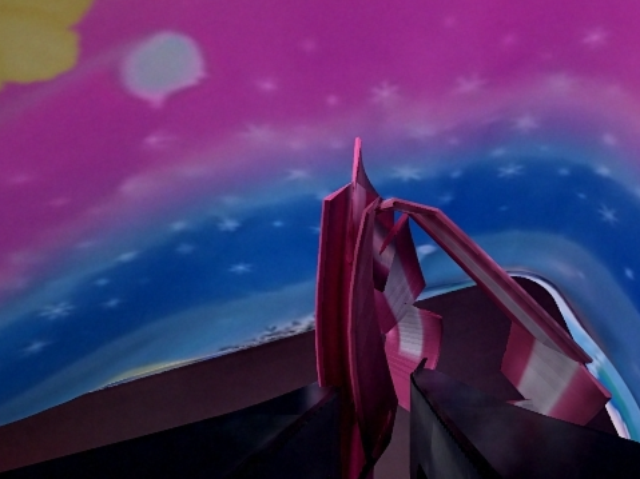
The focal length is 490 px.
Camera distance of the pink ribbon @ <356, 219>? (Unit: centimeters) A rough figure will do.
8
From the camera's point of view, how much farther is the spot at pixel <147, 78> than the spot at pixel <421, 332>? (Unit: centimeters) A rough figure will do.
11
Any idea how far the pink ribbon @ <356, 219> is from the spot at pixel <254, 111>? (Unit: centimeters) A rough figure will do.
24
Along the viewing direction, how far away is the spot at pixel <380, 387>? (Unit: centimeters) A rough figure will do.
9
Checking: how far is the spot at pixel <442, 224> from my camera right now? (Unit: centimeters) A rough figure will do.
7
